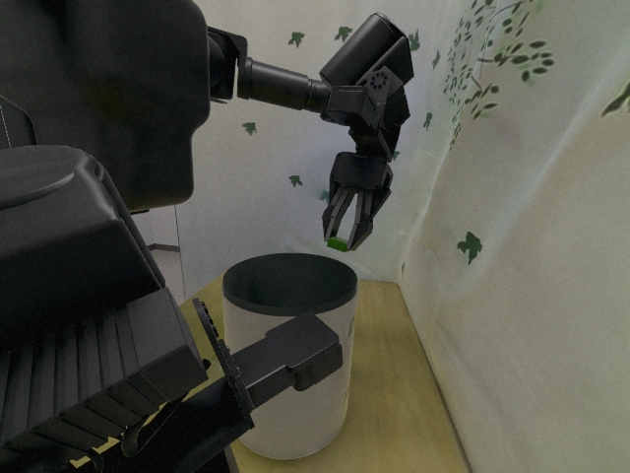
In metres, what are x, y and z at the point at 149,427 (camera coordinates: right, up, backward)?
(-0.093, -0.106, -0.142)

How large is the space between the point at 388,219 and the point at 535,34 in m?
0.555

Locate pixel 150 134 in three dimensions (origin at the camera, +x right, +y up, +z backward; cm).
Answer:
(-25.8, 16.0, -40.0)

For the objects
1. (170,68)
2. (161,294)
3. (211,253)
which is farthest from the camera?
(211,253)

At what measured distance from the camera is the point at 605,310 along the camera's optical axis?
0.173 metres

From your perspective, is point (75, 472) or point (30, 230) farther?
point (75, 472)

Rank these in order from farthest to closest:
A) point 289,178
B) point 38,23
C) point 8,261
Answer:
point 289,178, point 38,23, point 8,261

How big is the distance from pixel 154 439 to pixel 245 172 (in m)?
0.782

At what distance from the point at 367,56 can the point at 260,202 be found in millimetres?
580

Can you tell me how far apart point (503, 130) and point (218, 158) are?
0.784 meters

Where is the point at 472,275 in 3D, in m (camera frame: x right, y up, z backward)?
(0.223, -0.055, -0.360)

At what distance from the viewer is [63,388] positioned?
0.104 m

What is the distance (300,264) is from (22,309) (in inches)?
13.95

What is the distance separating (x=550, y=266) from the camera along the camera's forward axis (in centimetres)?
21.0

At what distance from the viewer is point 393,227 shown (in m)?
0.789

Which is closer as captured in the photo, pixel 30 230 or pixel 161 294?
pixel 30 230

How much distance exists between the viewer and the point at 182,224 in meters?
0.936

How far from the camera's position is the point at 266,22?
0.741 metres

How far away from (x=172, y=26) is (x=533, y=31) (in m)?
0.474

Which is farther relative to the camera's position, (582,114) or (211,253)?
(211,253)

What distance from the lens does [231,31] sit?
2.461 ft

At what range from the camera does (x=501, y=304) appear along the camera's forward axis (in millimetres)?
276

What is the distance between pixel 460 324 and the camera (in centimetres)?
35.9
